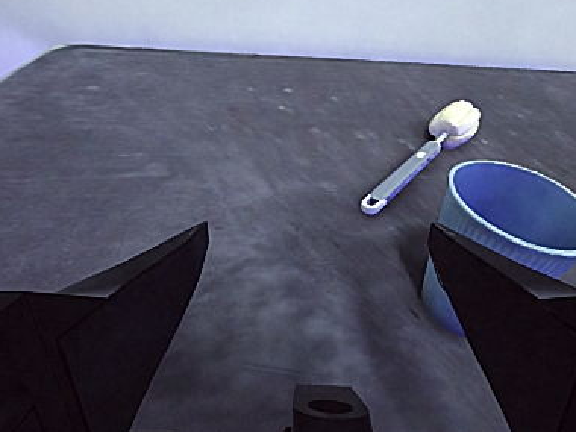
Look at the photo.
How far does the camera sit from the spot at (323, 79)?
A. 99 cm
B. 60 cm
C. 36 cm
Answer: B. 60 cm
Which is closer: the spot at (294, 144), the spot at (150, 172)?
A. the spot at (150, 172)
B. the spot at (294, 144)
Answer: A. the spot at (150, 172)
how far away is the cup brush at (464, 115) from the camera in this shot
A. 11 cm
B. 42 cm
C. 22 cm
Answer: B. 42 cm
How far from the camera would you say the spot at (391, 8) is?
A. 64 cm
B. 35 cm
C. 20 cm
Answer: A. 64 cm
